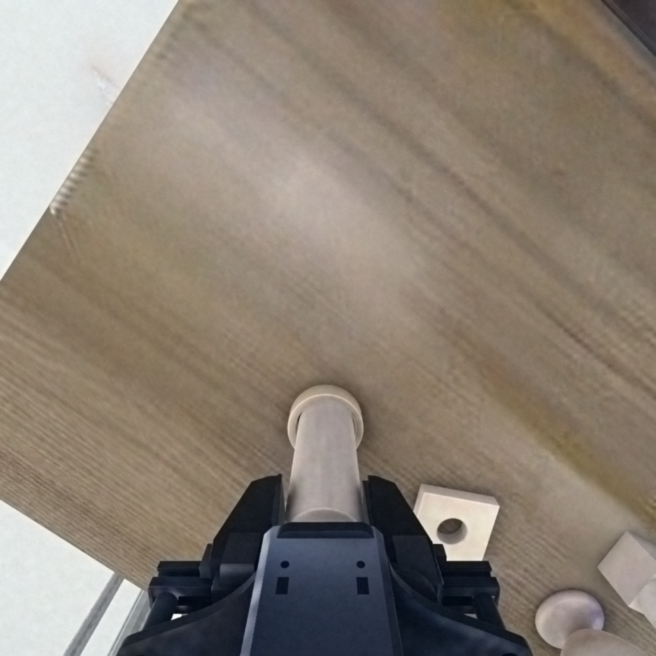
Input: Nearer to camera: the cube block at column 633, row 574, or the thick cylinder at column 323, row 439? Answer in JSON.
Output: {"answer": "thick cylinder"}
Input: What's the camera's distance to the ring at column 355, row 411 in centimeters? No need to be exact. Answer in JSON.
Output: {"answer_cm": 24}
Input: Give me the range from the camera to the spot at pixel column 469, row 259. Use centimeters. No need to be exact. Answer in JSON.
Output: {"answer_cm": 23}
